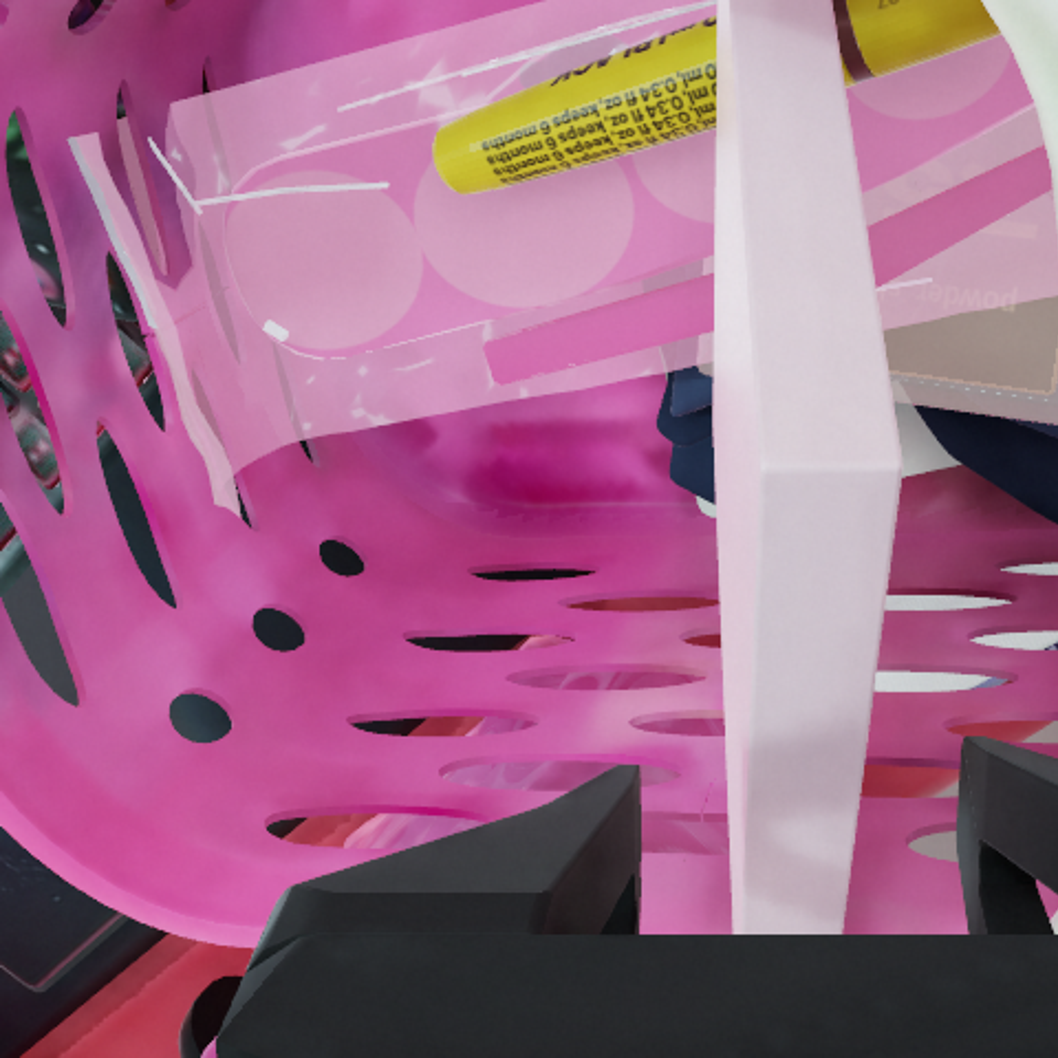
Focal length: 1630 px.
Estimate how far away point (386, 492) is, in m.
0.359
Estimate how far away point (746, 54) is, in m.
0.194
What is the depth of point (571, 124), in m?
0.267
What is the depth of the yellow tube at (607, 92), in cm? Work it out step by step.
Actual span ≈ 1.6 cm
Edges: (595, 59), (631, 153)
Apparent span = √((631 − 595)² + (153 − 59)²) = 101 px
Distance = focal length × actual span ÷ apparent span = 1630 × 1.6 ÷ 101 = 25.8 cm
